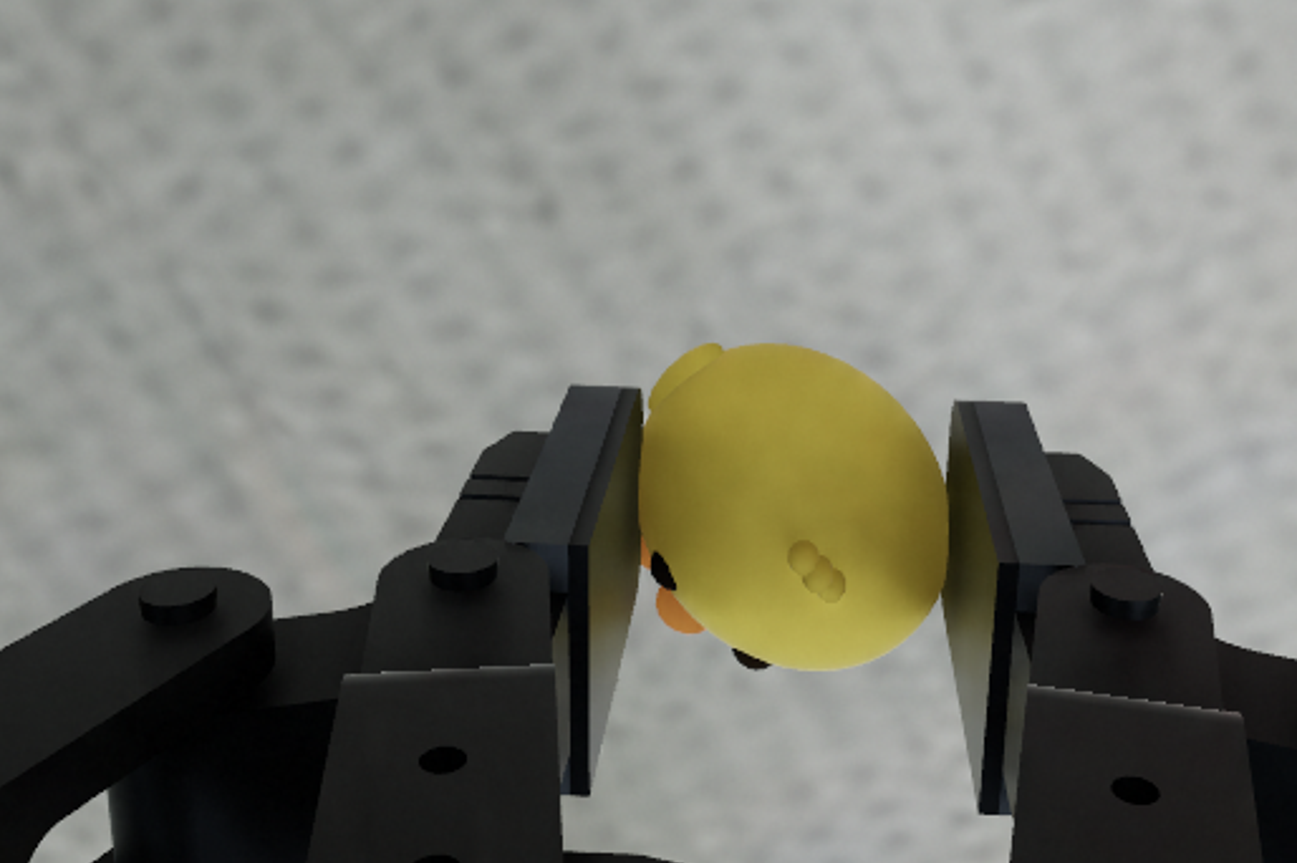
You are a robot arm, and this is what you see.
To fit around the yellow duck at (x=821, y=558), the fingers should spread 0.030 meters.
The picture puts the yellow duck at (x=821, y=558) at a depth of 0.143 meters.
